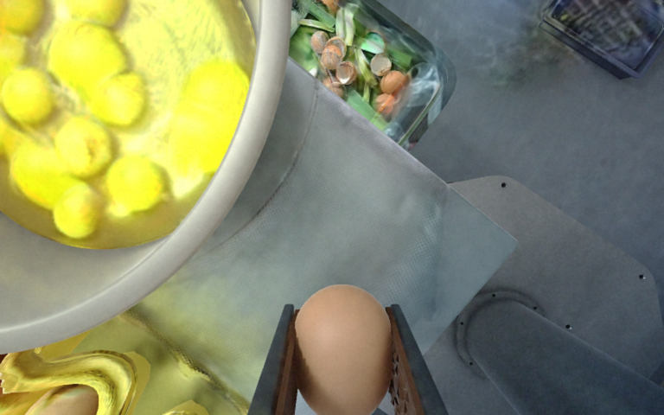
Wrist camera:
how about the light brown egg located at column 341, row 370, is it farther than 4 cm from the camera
yes

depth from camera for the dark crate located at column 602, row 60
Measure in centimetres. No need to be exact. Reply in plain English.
The z-distance from the camera to the dark crate located at column 602, row 60 is 88 cm.

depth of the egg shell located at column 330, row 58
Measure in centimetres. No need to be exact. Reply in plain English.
From the lens, the egg shell located at column 330, row 58 is about 52 cm away.

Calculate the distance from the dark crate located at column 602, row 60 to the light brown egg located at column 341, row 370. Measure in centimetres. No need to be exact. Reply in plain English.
A string stretched from the dark crate located at column 602, row 60 to the light brown egg located at column 341, row 370 would measure 128 cm.

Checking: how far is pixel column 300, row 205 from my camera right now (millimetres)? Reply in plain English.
Pixel column 300, row 205 is at a depth of 182 mm.

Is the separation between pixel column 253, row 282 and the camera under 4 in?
no

